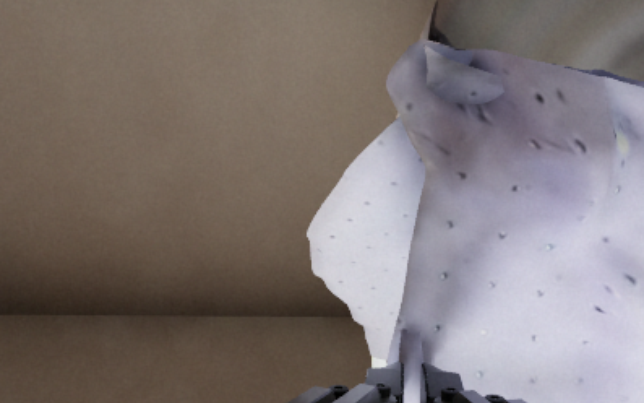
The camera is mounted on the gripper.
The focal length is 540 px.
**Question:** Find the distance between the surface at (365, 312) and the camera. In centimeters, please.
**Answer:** 35.2 cm.

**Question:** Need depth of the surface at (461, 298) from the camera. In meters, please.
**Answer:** 0.221 m.

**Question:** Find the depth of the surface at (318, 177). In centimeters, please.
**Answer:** 117.5 cm.

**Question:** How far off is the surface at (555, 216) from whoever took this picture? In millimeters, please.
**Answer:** 202 mm.

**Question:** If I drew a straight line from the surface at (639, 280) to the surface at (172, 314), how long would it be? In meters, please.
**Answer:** 1.143 m.

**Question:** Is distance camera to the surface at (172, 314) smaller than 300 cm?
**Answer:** Yep.

